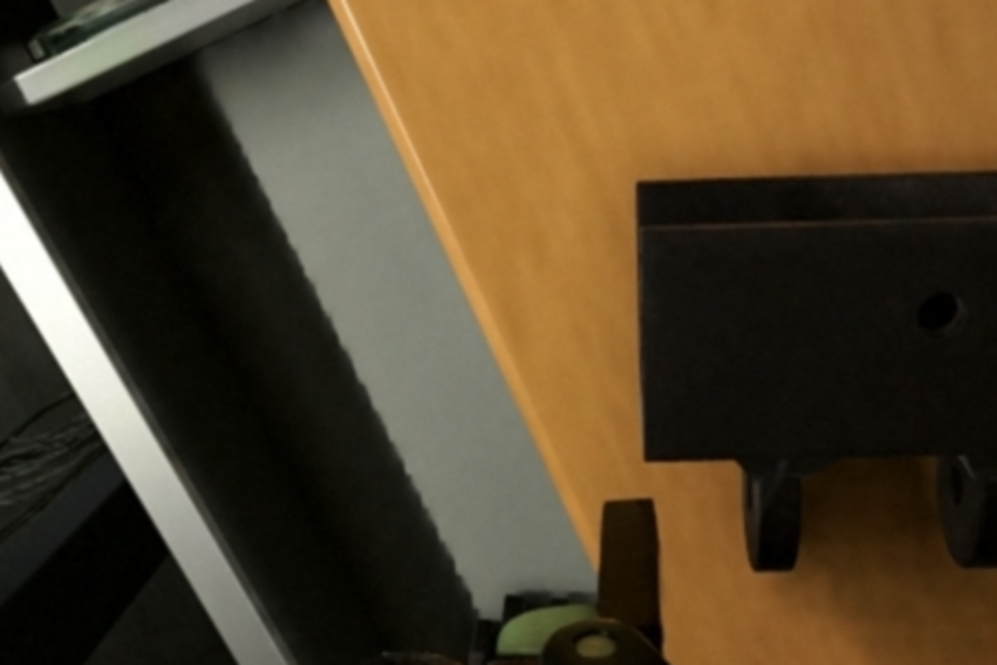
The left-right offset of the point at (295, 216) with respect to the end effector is 150 mm to the left.
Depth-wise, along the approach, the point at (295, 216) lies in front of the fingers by 265 mm.
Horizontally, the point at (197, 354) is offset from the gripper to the left.
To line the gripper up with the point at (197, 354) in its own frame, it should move 184 mm to the left and 50 mm down.
